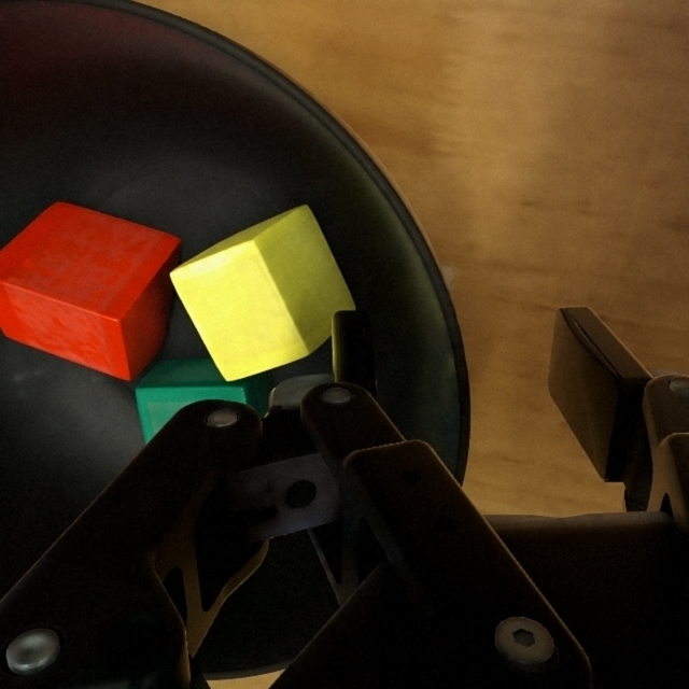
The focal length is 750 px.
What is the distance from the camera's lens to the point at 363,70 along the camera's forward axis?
0.194 m

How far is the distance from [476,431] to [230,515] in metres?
0.126

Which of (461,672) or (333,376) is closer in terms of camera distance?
(461,672)

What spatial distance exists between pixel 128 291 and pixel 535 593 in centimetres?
14.9

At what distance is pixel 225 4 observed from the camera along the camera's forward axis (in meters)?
0.195

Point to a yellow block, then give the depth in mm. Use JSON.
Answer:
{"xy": [270, 305], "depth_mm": 190}

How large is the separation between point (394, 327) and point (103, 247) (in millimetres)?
84

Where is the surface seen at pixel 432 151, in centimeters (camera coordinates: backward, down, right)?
(-19.8, -5.1, 2.3)

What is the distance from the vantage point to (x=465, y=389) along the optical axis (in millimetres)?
150

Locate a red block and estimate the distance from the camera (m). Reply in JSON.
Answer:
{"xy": [67, 306], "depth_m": 0.191}

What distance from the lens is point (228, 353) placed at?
0.200m

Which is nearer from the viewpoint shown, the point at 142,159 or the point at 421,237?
the point at 421,237

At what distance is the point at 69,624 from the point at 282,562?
149 millimetres

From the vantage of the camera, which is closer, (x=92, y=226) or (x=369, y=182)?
(x=369, y=182)

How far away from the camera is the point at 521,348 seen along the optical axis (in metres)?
0.215

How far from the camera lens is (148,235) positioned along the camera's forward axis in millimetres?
216

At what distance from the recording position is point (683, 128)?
0.602 ft

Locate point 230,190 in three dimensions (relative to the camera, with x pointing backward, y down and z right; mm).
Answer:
(-210, -43, -32)

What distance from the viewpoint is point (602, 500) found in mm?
229
